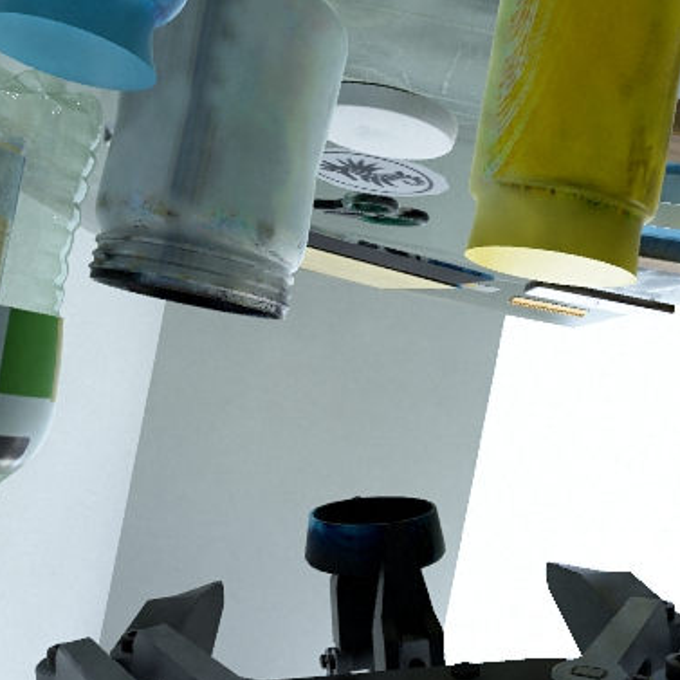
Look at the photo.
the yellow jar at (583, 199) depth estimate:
23.5 cm
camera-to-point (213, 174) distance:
31.9 cm
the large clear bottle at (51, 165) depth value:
51.9 cm
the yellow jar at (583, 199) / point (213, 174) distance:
14.7 cm
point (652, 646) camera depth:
13.7 cm
